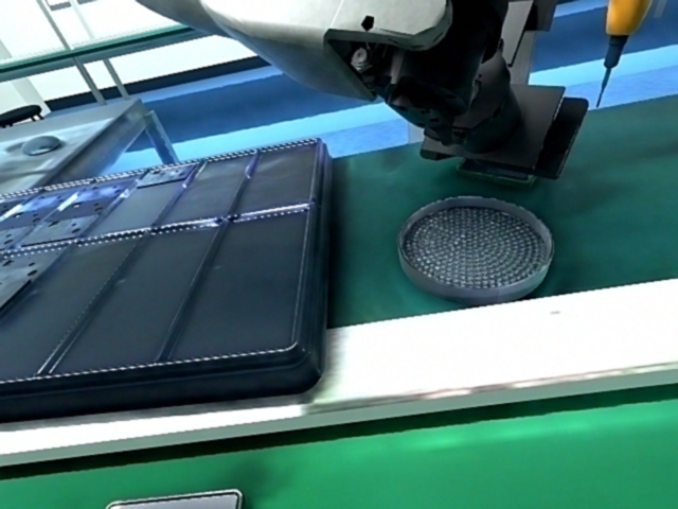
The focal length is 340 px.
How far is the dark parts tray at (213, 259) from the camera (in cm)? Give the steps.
Actual size ≈ 27.2 cm
Edge pixels: (19, 294), (328, 264)
Size in the image = √((328 − 19)² + (294 − 264)²) = 310 px
Distance from the camera = focal length × actual size / size in the image = 340 × 27.2 / 310 = 29.8 cm
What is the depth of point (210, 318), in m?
0.23
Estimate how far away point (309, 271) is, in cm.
25.4
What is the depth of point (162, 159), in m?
1.12
